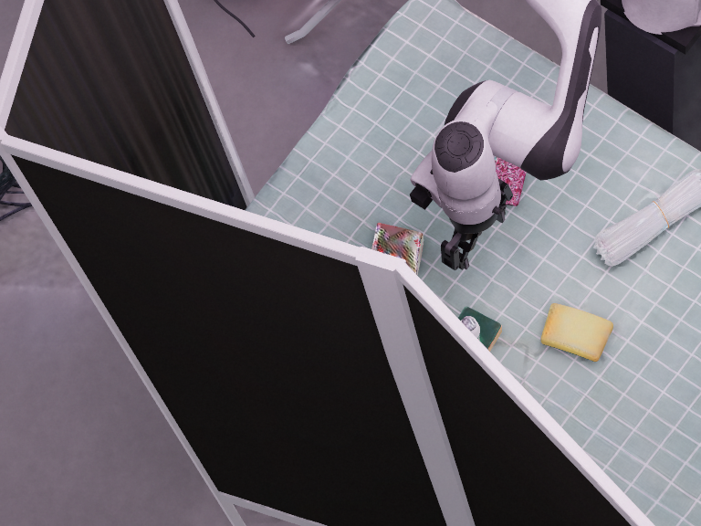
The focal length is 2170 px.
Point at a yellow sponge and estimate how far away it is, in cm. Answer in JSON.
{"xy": [563, 335], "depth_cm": 340.5}
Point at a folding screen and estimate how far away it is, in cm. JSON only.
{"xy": [226, 306], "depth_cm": 286.8}
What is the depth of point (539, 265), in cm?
349.1
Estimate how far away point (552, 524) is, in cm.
278.9
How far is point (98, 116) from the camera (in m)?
3.003
